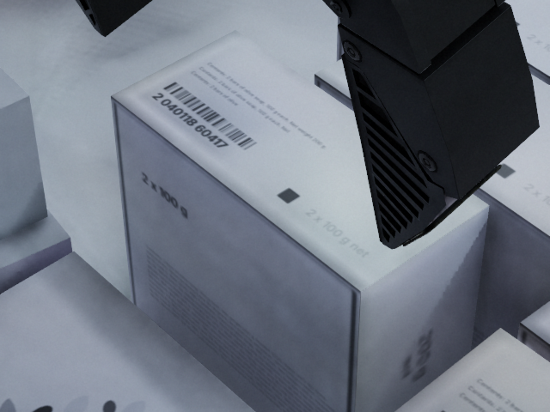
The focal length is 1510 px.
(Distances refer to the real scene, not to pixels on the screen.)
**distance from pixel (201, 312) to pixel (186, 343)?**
About 0.9in.

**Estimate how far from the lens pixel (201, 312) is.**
About 17.7in.

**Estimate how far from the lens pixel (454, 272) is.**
About 15.8in.

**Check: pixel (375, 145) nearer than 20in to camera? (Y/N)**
Y.

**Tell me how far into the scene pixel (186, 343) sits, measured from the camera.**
About 18.4in.

